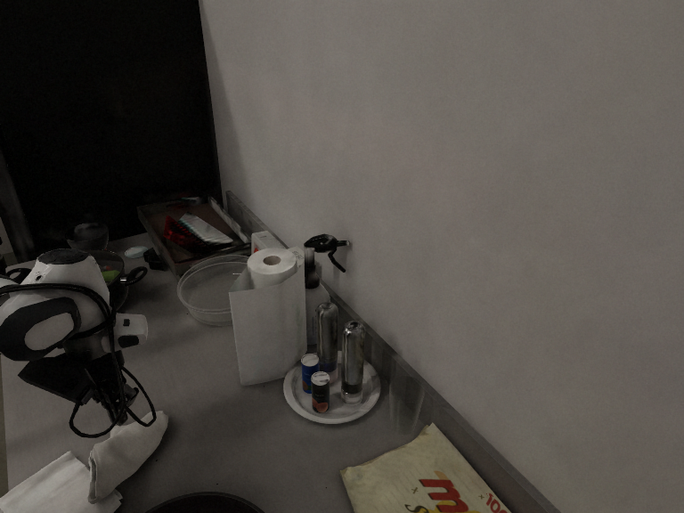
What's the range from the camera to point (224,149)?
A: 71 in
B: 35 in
A
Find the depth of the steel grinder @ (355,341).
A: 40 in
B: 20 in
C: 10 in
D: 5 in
A
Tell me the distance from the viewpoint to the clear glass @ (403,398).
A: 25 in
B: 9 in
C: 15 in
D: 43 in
D
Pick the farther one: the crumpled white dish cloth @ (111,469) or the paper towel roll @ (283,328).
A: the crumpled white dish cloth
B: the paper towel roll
B
